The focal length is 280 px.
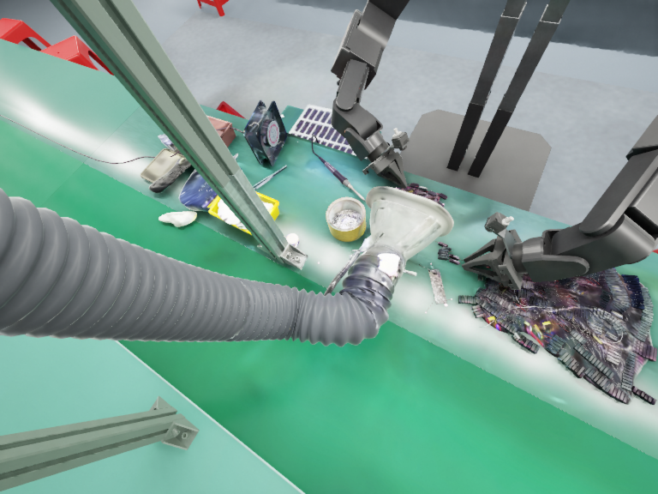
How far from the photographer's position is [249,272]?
68.6 centimetres

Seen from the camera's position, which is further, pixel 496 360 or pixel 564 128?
pixel 564 128

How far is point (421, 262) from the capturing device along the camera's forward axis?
62.9 centimetres

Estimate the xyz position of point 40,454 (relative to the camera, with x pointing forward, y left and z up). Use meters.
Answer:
(0.324, 0.333, -0.240)

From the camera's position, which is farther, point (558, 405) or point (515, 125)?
point (515, 125)

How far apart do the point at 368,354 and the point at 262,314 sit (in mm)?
288

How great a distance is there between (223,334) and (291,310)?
0.346 ft

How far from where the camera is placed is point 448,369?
538 mm

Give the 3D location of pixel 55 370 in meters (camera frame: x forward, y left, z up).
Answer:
(0.654, 0.638, -0.286)

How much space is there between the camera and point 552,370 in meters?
0.512

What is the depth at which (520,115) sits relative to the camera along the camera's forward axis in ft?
5.484

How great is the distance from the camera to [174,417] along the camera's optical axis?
54.8 cm

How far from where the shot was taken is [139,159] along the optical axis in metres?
0.908

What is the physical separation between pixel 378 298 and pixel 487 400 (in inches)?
11.90

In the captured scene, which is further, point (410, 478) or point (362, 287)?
point (410, 478)

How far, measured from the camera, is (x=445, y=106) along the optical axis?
1.787 meters

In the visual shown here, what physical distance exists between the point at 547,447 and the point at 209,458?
1.972ft
